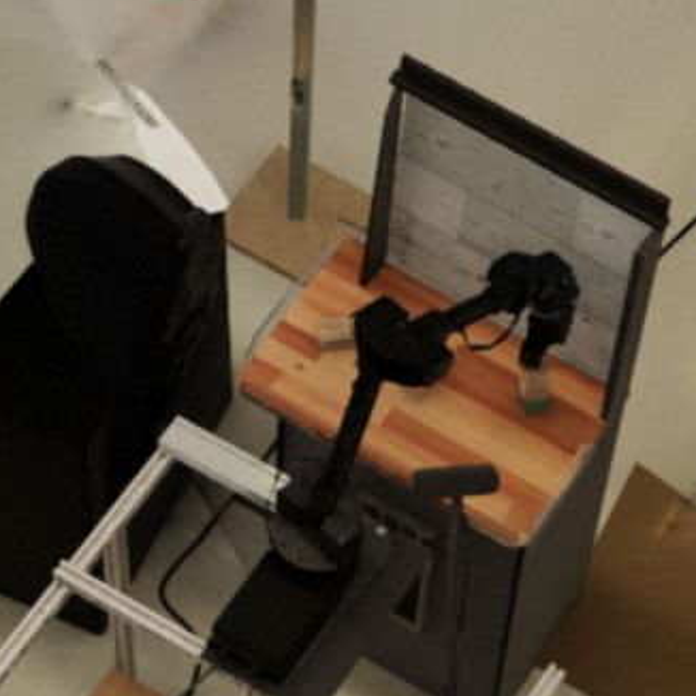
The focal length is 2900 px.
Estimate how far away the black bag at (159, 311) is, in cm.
352.5
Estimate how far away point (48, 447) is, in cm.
340.5
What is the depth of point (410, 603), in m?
3.621
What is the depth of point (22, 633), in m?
3.210
